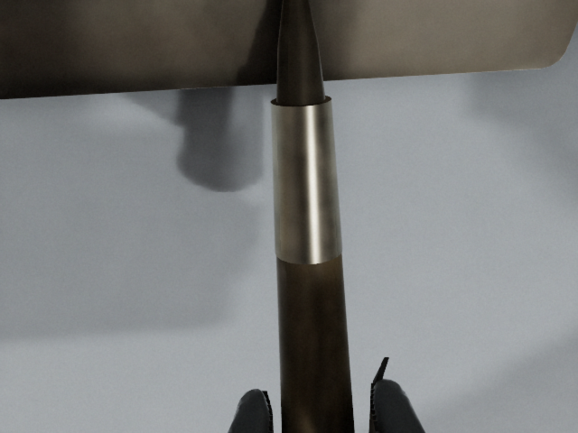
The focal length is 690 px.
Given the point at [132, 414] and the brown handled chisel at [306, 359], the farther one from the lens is the point at [132, 414].
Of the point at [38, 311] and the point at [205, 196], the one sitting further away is the point at [38, 311].
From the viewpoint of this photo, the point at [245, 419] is 9.7 centimetres away.
